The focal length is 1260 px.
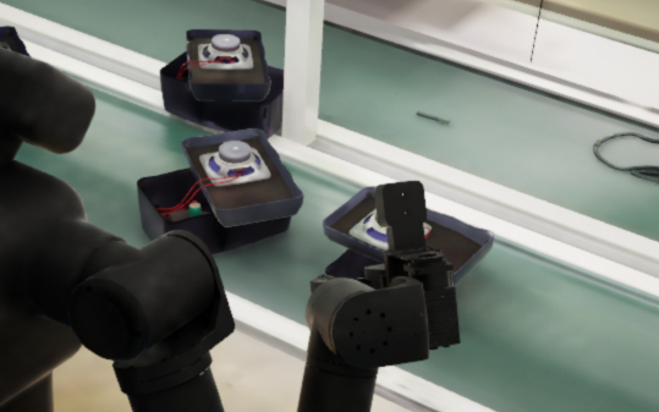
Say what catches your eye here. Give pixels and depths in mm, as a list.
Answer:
- cable (640, 171): 2313 mm

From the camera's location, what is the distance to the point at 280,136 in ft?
7.736

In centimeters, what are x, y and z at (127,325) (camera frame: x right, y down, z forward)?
(-18.5, 11.0, 116.1)

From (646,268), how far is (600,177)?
27.9 cm

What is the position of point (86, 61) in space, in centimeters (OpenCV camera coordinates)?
(-49.2, -29.2, 256.0)

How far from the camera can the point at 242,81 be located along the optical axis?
90.53 inches

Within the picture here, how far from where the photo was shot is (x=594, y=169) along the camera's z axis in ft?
7.631

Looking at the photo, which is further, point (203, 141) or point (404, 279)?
point (203, 141)

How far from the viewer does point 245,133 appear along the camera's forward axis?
2153 millimetres

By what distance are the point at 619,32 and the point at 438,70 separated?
838mm

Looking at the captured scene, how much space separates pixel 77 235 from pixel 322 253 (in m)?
0.877

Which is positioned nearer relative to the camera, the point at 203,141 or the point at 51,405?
the point at 51,405

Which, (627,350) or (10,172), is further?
(627,350)

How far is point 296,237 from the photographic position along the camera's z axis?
2095 mm

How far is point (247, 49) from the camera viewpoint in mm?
2392

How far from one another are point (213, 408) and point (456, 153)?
1.215m

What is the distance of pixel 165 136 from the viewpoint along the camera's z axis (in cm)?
234.1

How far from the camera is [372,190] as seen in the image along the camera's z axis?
202.5cm
